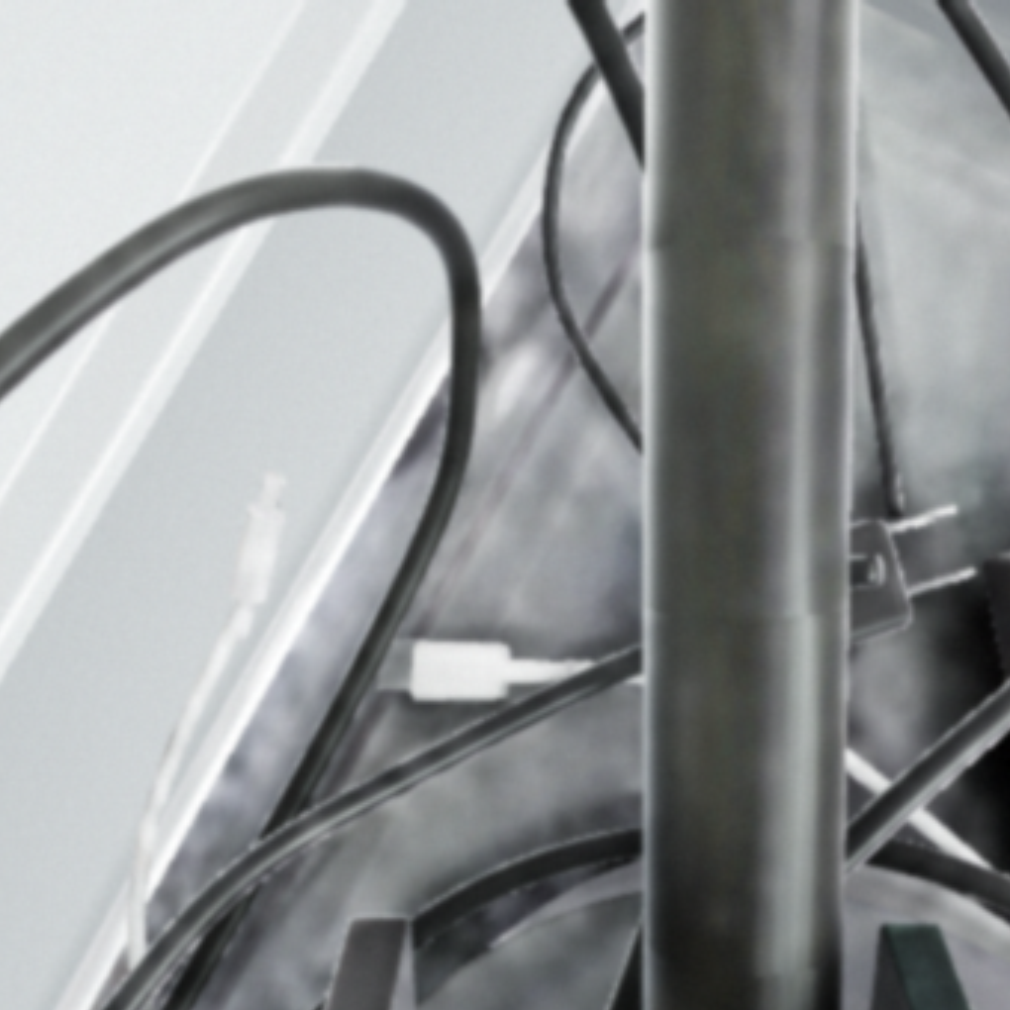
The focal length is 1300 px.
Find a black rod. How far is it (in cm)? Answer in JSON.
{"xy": [717, 949], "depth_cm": 15.0}
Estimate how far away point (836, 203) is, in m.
0.144
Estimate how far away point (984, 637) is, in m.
0.277
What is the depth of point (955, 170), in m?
0.288
